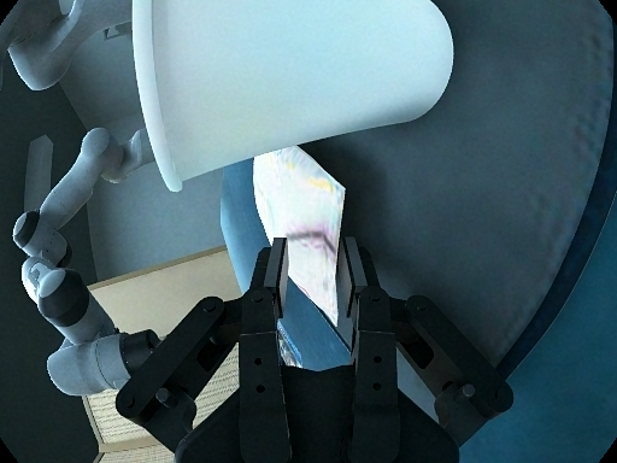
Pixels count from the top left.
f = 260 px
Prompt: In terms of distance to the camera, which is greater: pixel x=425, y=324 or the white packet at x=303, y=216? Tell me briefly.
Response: The white packet at x=303, y=216 is more distant.

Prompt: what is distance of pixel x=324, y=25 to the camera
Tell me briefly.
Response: Roughly 0.037 meters from the viewpoint.

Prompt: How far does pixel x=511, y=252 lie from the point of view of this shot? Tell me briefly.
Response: Close to 0.064 meters.

